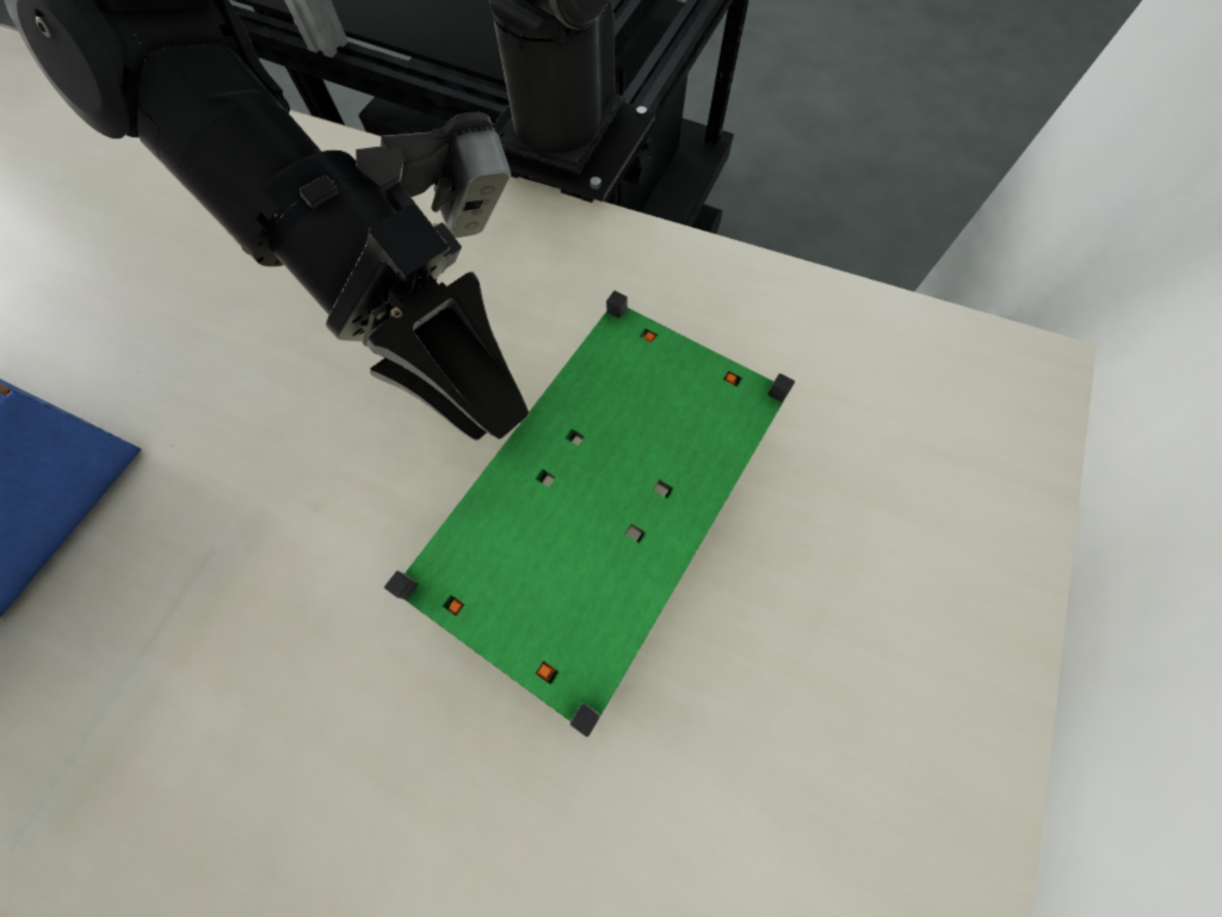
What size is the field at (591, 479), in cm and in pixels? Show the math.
Physical size ≈ 20.5 cm
Endpoints: (487, 660), (677, 333)
Size in pixels = sqrt((677 - 487)^2 + (660 - 333)^2) = 378 px
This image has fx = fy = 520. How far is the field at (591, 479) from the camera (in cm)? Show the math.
Distance = focal length * physical size / size in pixels = 520 * 20.5 / 378 = 28.2 cm
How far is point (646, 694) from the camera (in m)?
0.296
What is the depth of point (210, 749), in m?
0.291
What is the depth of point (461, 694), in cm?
29.8
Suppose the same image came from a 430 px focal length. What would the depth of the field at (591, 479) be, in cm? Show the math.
Distance = focal length * physical size / size in pixels = 430 * 20.5 / 378 = 23.3 cm
